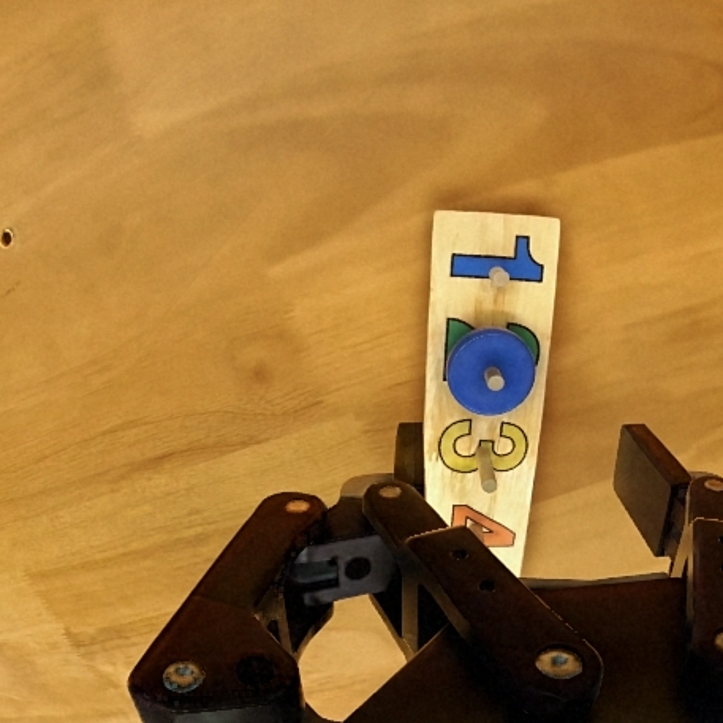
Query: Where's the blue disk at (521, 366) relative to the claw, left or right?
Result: right
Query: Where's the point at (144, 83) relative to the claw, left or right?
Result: left
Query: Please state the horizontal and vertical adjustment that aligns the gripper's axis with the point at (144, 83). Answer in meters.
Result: left 0.150; up 0.129
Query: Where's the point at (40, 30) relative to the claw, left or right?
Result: left
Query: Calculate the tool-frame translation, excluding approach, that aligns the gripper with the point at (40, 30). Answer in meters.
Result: left 0.209; up 0.168
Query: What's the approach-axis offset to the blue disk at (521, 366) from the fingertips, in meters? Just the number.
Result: 0.083
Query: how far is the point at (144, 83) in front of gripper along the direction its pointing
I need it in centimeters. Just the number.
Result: 10.3
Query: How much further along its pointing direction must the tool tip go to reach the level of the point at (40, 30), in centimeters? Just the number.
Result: 10.2
